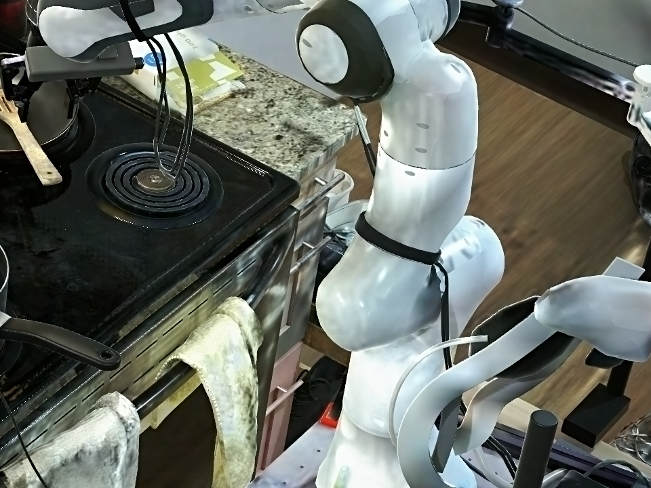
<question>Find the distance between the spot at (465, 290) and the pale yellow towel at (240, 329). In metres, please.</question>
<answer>0.48 m</answer>
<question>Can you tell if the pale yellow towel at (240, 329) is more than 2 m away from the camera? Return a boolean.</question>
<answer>True</answer>
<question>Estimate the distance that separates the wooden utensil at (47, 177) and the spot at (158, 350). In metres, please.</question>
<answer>0.27 m</answer>
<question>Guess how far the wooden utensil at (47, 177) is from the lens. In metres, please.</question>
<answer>3.05 m</answer>
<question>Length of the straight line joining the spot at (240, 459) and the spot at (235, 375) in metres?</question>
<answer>0.12 m</answer>
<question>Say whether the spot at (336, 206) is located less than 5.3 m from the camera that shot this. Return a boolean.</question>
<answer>True</answer>
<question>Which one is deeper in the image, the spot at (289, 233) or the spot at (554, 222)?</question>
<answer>The spot at (554, 222)</answer>
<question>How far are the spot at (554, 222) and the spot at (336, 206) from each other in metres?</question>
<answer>0.98 m</answer>
